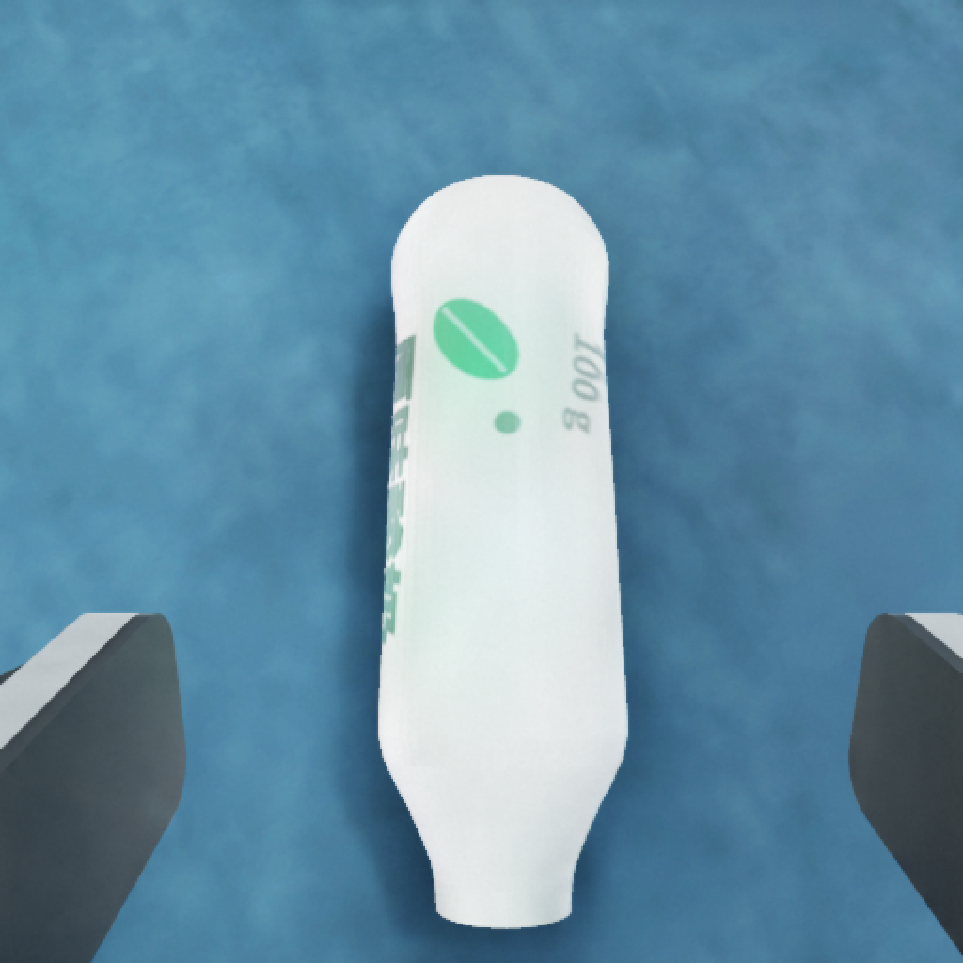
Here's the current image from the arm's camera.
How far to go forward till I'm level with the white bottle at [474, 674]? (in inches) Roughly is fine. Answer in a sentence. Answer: Measured along the approach axis, the fingertips are short of the white bottle at [474, 674] by 1 in.
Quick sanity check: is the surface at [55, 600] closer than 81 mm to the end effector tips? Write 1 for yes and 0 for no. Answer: 0
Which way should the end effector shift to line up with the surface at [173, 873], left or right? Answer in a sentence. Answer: To grasp the surface at [173, 873], the jaws have to slide left.
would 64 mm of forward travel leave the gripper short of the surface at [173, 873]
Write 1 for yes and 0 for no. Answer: 0
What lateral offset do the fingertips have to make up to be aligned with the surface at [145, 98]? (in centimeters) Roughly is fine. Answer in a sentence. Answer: Relative to the jaws, the side-to-side position of the surface at [145, 98] is 8 cm left.
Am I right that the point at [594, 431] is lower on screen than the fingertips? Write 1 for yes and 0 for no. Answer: 0.
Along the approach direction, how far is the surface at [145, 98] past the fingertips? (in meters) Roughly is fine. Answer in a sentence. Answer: The remaining forward travel before the fingers are even with the surface at [145, 98] is 0.13 m.
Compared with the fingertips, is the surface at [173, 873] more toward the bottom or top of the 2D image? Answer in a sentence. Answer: The surface at [173, 873] is nearer the bottom of the 2D image than the fingertips.
